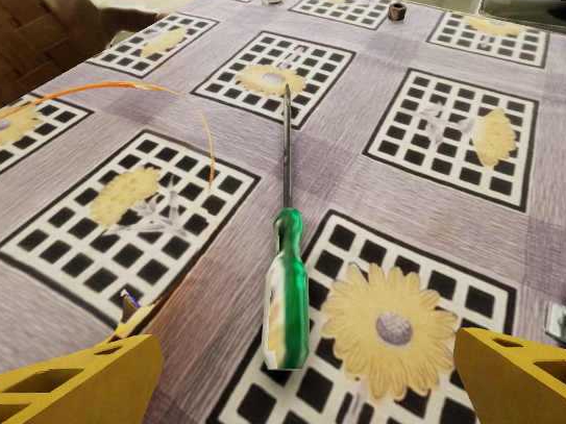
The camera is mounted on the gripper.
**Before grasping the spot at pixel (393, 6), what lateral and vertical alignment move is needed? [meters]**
right 0.104 and up 0.190

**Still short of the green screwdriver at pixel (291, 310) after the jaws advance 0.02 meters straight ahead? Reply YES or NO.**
YES.

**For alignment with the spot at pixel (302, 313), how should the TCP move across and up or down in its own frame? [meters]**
left 0.001 and down 0.022

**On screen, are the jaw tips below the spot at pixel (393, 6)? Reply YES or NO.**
YES.

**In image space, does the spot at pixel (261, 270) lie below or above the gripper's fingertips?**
Above.

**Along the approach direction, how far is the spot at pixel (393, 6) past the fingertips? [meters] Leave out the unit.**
0.310

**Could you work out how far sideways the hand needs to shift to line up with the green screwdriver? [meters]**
left 0.006

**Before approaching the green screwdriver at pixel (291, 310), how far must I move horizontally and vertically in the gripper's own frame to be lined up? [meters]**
left 0.006 and down 0.019

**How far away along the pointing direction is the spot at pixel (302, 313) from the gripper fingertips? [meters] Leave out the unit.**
0.041

